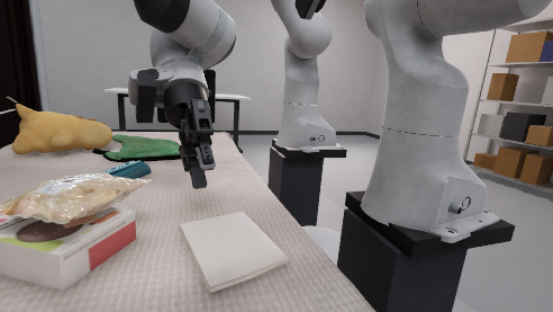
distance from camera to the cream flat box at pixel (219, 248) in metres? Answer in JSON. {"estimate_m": 0.345}
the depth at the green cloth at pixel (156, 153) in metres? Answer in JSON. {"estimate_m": 0.718}
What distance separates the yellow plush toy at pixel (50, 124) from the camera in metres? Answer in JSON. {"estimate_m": 0.698}
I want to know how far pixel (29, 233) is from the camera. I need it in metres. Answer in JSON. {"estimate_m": 0.299}
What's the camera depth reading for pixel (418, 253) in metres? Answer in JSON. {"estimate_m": 0.366}
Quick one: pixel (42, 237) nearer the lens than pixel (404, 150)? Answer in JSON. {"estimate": true}
